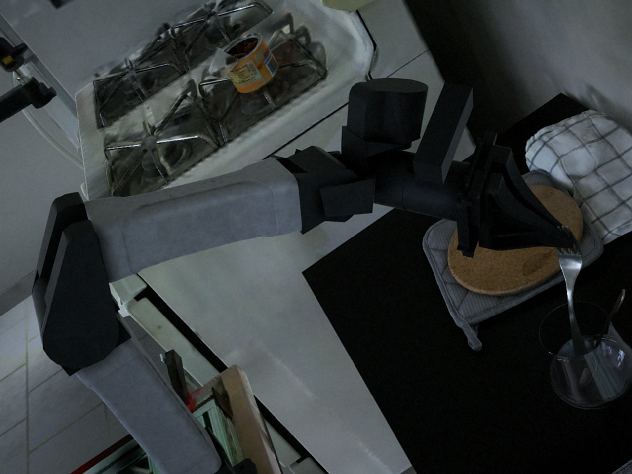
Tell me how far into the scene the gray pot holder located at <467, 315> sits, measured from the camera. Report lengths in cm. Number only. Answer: 97.6
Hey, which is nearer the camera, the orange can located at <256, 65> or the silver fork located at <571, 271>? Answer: silver fork
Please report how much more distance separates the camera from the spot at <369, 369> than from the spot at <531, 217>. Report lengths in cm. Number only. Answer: 30.3
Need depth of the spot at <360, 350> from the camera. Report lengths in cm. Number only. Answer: 104.1
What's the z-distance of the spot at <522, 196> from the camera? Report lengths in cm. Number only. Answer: 71.0
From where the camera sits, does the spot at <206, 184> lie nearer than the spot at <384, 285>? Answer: yep
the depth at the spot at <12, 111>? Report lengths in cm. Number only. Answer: 106.2
